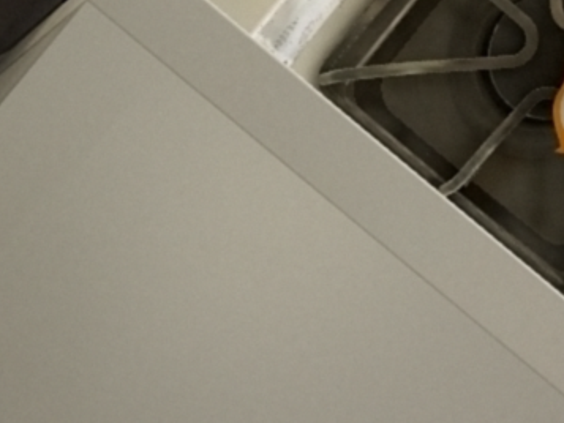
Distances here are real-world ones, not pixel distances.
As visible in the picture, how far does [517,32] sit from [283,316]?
687 mm

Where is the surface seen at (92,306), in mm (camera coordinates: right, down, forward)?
(-92, 47, 2434)

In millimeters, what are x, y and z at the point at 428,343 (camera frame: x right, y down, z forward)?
(72, 65, 2458)

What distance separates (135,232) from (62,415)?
0.096 meters

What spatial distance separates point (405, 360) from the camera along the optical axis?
2.456m

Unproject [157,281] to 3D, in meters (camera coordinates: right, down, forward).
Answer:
(-0.061, 0.034, 2.440)

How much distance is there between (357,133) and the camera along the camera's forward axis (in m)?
2.458

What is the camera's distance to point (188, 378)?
8.003 feet

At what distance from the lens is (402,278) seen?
96.77 inches

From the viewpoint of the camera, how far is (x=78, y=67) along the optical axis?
244.0 centimetres

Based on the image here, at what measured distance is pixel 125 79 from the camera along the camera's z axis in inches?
96.18

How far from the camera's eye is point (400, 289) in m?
2.458

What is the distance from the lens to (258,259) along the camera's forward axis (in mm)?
2448

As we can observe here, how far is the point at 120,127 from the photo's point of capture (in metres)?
2.441
